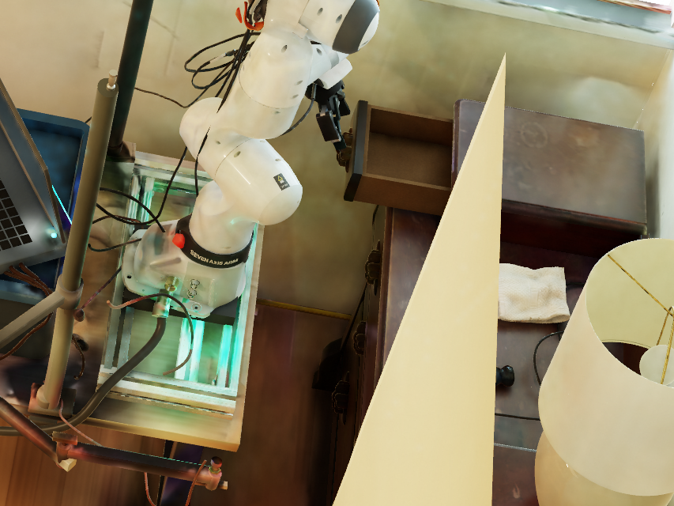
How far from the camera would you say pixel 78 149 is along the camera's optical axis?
4.065m

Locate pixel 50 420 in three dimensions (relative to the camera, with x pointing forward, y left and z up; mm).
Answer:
(3970, 494, -289)

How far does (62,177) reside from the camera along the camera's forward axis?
13.193 feet

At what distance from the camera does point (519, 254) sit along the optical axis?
4332mm

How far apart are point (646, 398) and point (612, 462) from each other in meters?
0.170

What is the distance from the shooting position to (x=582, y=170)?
4.323 m

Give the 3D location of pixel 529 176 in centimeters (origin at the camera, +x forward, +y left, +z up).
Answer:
(428.7, -35.8, 14.2)

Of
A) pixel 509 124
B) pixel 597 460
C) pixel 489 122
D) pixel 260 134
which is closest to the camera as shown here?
pixel 489 122

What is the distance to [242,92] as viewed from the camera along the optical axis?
3.682m

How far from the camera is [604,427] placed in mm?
3438

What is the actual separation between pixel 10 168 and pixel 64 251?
18.3 cm

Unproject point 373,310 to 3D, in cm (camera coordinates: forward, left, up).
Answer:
(437.9, -6.9, -10.9)

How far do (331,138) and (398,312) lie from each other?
0.342 meters

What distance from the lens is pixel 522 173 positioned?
168.85 inches

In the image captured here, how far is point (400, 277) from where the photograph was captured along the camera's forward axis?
4242 mm

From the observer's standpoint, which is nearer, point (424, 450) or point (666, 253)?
point (424, 450)

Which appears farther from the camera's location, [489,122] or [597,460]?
[597,460]

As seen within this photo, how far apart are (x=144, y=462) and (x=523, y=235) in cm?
112.9

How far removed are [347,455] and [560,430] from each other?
115.8cm

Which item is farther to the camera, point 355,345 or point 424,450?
point 355,345

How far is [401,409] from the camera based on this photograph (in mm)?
2842

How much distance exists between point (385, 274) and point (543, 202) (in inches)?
12.70

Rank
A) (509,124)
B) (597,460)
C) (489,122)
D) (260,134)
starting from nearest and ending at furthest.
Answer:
(489,122), (597,460), (260,134), (509,124)
